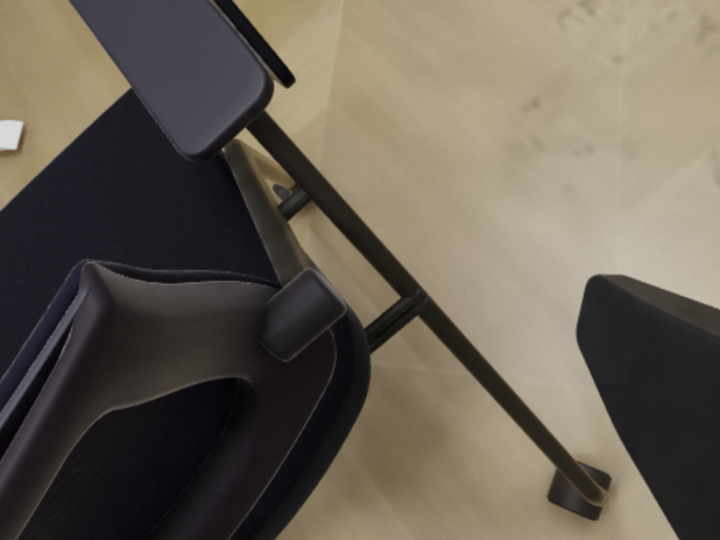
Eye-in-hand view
What is the true 3D distance from the black chair at [197, 307] to the point at [648, 265]?
A: 134.0 cm
B: 76.6 cm

B

How far is it from the point at [536, 119] over to the point at [536, 524]?
A: 20.6 cm
B: 32.1 cm
C: 78.2 cm
D: 50.1 cm

D

I'm trying to figure out how much farther back the point at [55, 109] is than the point at [342, 183]. Any idea?
A: 78.1 cm
B: 37.1 cm
C: 25.6 cm
D: 53.9 cm

C

Length of the straight line joining the point at [342, 183] and the point at [254, 115]?
A: 35.7 cm
B: 159.5 cm
C: 336.9 cm
D: 75.5 cm

D

For this image, determine the depth of the black chair at [197, 307].
A: 36.5 cm
B: 23.8 cm

A

Is the point at [308, 483] at less than 130 cm from the camera?
A: Yes
B: No

A

